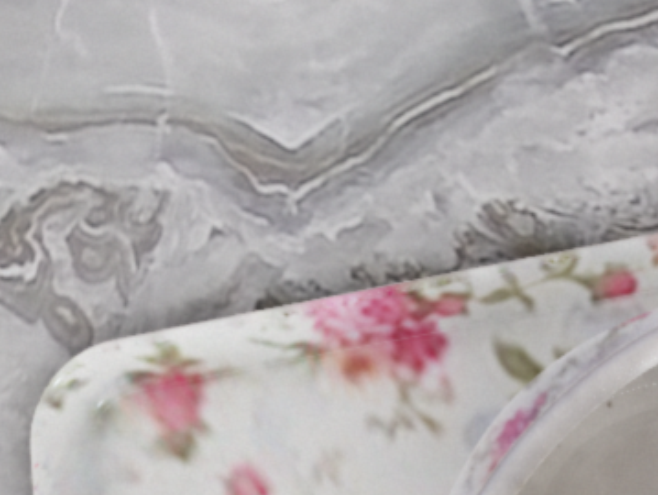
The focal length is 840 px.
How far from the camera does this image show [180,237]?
235mm

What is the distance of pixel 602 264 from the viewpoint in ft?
0.673

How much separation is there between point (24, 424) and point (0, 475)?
1.4 centimetres

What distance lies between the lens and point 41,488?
0.209 meters

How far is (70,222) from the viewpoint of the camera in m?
0.240

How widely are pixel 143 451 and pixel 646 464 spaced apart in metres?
0.131

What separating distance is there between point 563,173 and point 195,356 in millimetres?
109

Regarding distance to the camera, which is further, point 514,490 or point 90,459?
point 90,459

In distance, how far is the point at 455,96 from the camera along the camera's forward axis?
232 millimetres

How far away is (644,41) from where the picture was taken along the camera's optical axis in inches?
8.99

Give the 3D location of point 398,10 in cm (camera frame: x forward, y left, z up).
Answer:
(23.9, -2.0, 6.8)

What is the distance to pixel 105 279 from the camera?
23.5 cm

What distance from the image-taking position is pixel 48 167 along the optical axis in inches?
9.59

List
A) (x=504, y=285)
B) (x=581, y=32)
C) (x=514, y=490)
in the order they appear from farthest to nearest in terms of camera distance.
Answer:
(x=581, y=32), (x=504, y=285), (x=514, y=490)

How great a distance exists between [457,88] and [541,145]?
28mm

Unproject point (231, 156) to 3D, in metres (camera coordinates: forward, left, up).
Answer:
(0.237, 0.027, 0.025)

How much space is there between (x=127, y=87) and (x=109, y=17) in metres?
0.023

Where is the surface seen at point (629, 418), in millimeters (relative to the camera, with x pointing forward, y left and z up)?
(140, -51, -29)

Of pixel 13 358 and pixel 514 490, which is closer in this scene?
pixel 514 490

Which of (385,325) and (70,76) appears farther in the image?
(70,76)

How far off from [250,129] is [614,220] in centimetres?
10.3

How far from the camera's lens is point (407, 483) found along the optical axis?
0.211 metres

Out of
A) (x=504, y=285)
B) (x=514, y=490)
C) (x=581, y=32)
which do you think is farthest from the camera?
(x=581, y=32)
